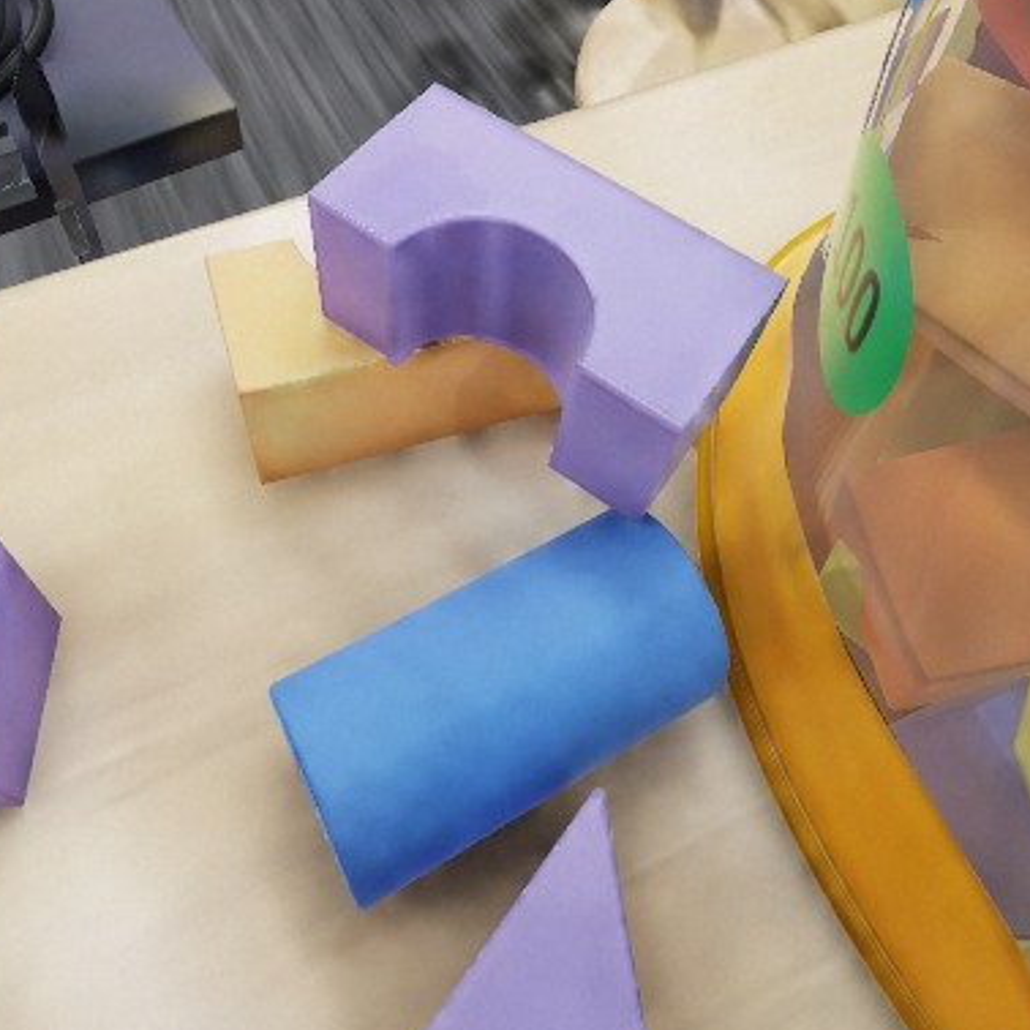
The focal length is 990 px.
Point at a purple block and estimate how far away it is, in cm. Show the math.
Pixel: (461, 262)
Endpoints: (345, 161), (718, 406)
Size in the image = sqrt((718 - 345)^2 + (406 - 161)^2) = 446 px
Physical size: about 7.7 cm
Distance = focal length * physical size / size in the image = 990 * 7.7 / 446 = 17.1 cm
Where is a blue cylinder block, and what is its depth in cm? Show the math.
Pixel: (535, 685)
Endpoints: (310, 800), (710, 593)
Size in the image = sqrt((710 - 310)^2 + (800 - 593)^2) = 450 px
Physical size: about 7.4 cm
Distance = focal length * physical size / size in the image = 990 * 7.4 / 450 = 16.3 cm
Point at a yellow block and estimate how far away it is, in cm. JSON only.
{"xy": [284, 336], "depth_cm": 19.9}
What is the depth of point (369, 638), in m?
0.172
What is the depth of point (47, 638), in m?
0.196
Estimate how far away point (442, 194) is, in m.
0.173
